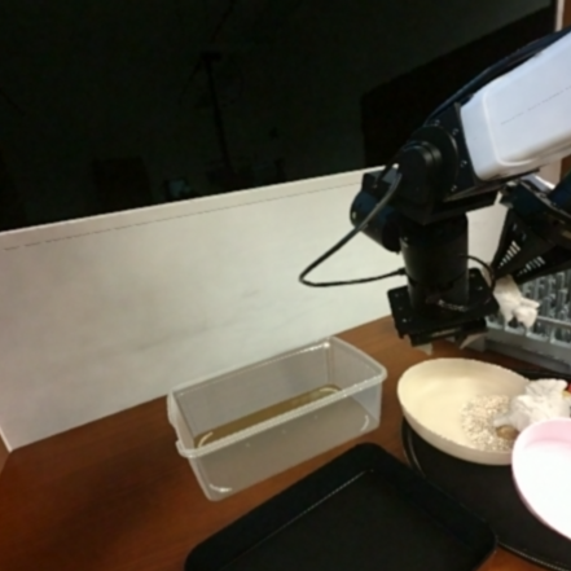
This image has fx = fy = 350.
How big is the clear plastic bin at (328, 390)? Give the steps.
True size ≈ 32.5 cm
Edge pixels: (179, 451), (376, 361)
Size in pixels = √((376 − 179)² + (451 − 361)²) = 217 px
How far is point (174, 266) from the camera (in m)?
0.711
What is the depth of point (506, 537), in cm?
36.8
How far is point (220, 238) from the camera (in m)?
0.737
